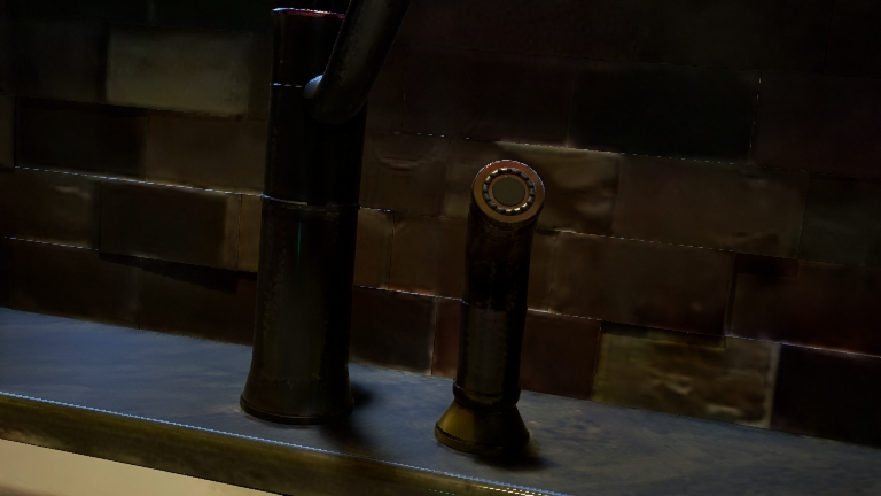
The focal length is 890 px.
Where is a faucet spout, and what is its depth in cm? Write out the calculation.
Pixel: (322, 98)
Opposite edges: (333, 44), (381, 69)
Size in the image = sqrt((381 - 333)**2 + (69 - 44)**2) = 54 px
Physical size ~ 2.2 cm
Depth = focal length * physical size / size in the image = 890 * 2.2 / 54 = 36.3 cm
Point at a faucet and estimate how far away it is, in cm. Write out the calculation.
Pixel: (294, 295)
Opposite edges: (295, 424), (328, 12)
Size in the image = sqrt((328 - 295)**2 + (424 - 12)**2) = 413 px
Physical size ~ 19.9 cm
Depth = focal length * physical size / size in the image = 890 * 19.9 / 413 = 42.9 cm
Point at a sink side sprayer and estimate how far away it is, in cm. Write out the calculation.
Pixel: (496, 366)
Opposite edges: (481, 409), (512, 160)
Size in the image = sqrt((512 - 481)**2 + (409 - 160)**2) = 251 px
Physical size ~ 12.1 cm
Depth = focal length * physical size / size in the image = 890 * 12.1 / 251 = 42.9 cm
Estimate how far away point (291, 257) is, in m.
0.431
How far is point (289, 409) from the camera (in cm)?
44.0
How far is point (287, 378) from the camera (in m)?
0.440
